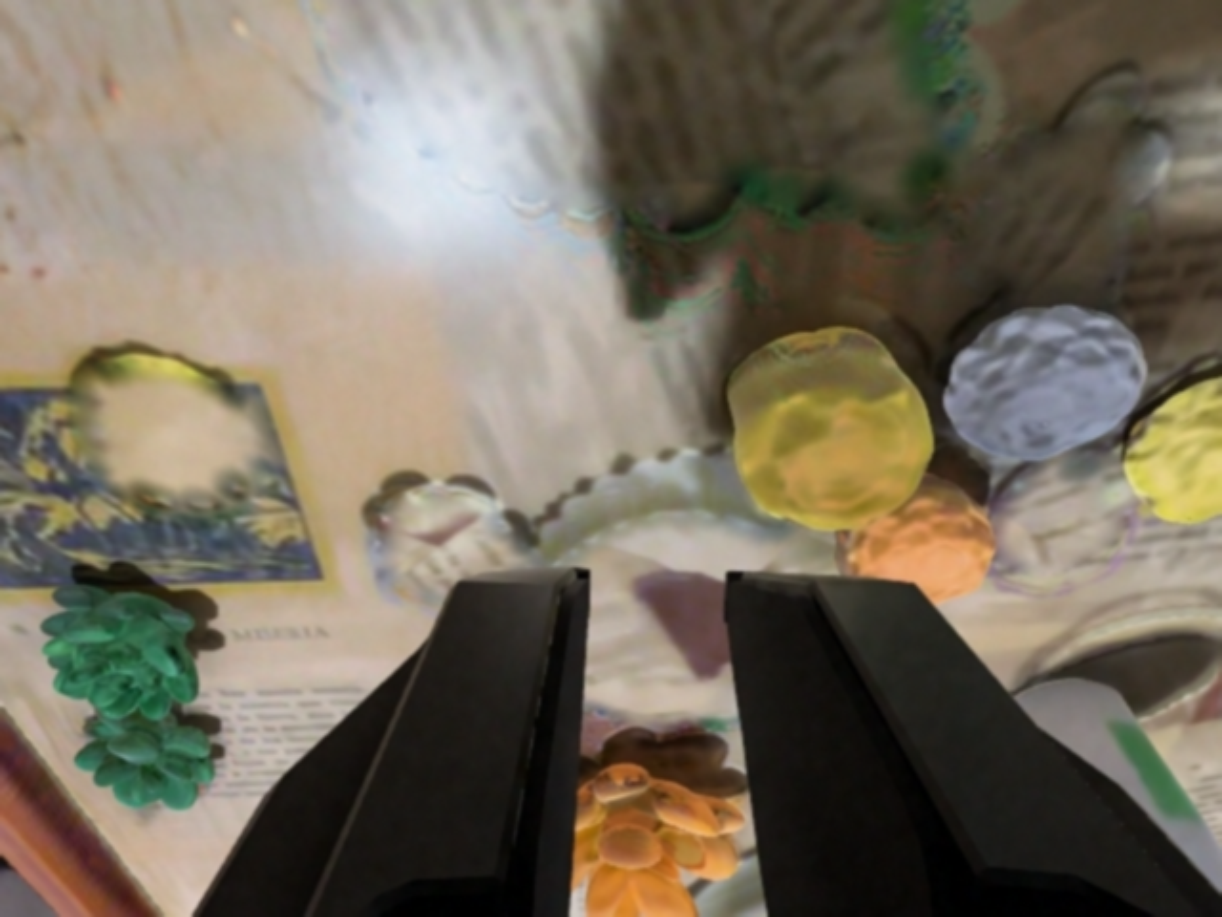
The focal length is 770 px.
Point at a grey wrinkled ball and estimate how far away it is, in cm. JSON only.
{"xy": [1066, 377], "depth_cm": 10.4}
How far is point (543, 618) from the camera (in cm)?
4.8
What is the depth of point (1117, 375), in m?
0.104
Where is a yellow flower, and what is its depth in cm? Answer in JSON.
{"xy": [789, 407], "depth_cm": 10.7}
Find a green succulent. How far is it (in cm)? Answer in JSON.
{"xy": [136, 751], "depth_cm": 15.7}
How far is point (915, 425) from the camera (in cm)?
10.9
